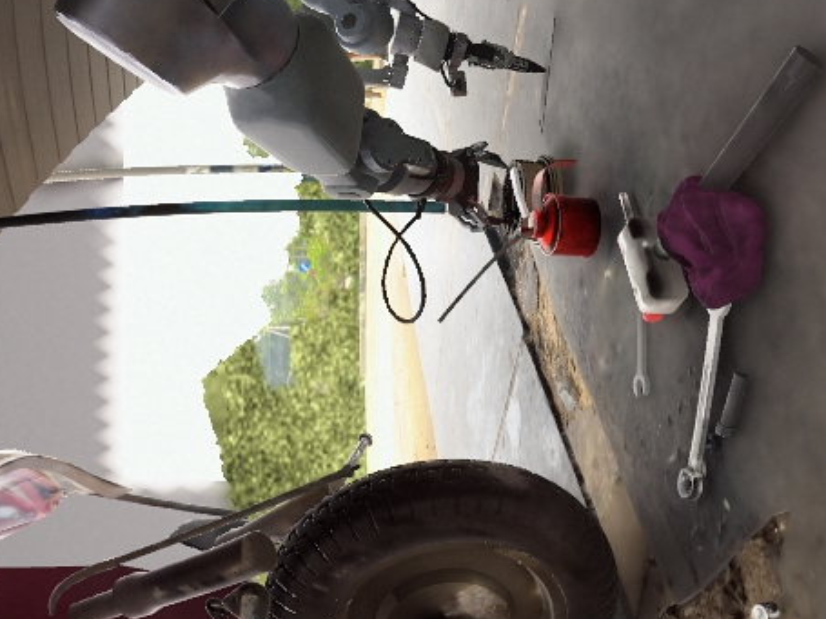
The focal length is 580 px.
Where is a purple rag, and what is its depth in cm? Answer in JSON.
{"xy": [705, 233], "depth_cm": 46.2}
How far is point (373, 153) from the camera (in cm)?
54.4
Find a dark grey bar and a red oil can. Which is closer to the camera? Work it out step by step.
Dark grey bar: at (797, 60), depth ≈ 33.8 cm
Red oil can: at (570, 220), depth ≈ 71.9 cm
Depths: 33.8 < 71.9
Closer to the camera: dark grey bar
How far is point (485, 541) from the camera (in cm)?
57.3
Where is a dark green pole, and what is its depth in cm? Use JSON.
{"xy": [227, 204], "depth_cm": 162.4}
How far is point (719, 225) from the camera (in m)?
0.456
